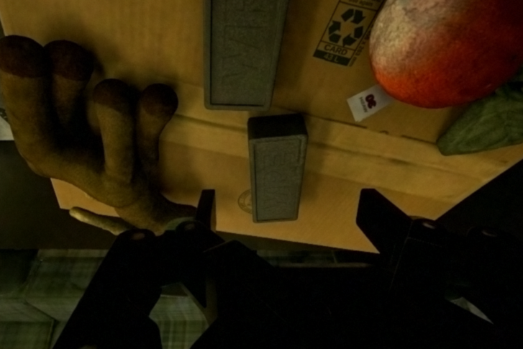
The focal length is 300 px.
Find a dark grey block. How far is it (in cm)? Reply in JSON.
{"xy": [254, 17], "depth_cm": 17.8}
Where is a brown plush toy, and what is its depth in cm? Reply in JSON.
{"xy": [48, 88], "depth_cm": 21.4}
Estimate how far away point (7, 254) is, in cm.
110.8
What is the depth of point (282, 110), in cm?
25.9
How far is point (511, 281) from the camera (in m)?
0.106
